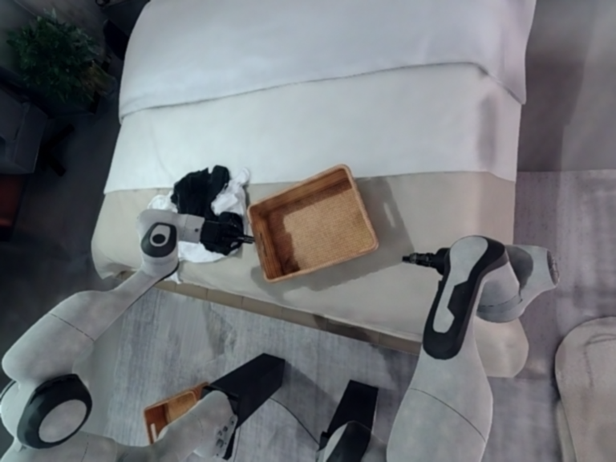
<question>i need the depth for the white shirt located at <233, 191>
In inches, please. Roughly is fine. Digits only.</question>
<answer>42</answer>
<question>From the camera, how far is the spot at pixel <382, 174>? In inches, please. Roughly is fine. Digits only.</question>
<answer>35</answer>
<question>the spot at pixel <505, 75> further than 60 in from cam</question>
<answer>nope</answer>
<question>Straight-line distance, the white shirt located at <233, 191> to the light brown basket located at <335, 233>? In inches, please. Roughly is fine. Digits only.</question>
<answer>19</answer>
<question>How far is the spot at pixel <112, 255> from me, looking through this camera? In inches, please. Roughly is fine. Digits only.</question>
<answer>53</answer>
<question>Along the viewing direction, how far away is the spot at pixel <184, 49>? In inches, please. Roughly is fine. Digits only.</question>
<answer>50</answer>
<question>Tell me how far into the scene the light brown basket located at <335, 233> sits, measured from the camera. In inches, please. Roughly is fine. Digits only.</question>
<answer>36</answer>
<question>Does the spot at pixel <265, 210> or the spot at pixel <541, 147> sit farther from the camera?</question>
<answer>spot at pixel <541, 147></answer>
